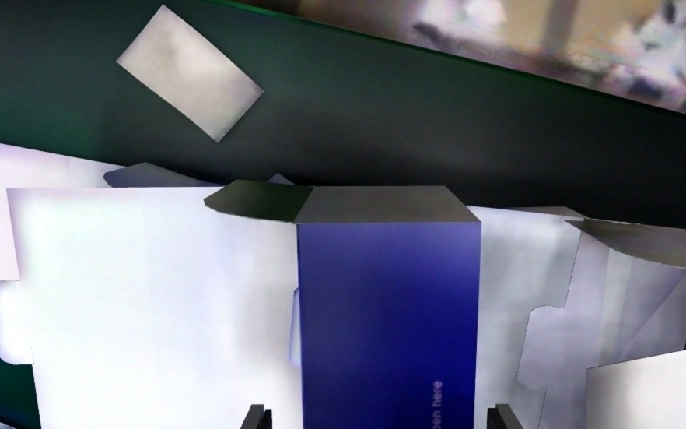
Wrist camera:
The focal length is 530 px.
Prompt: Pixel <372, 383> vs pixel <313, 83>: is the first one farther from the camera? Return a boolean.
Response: false

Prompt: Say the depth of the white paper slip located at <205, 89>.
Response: roughly 11.6 in

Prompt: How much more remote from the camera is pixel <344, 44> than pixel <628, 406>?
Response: roughly 5.4 in

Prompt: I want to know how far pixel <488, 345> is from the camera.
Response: roughly 9.6 in

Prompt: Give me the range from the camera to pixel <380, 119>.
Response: roughly 11.7 in

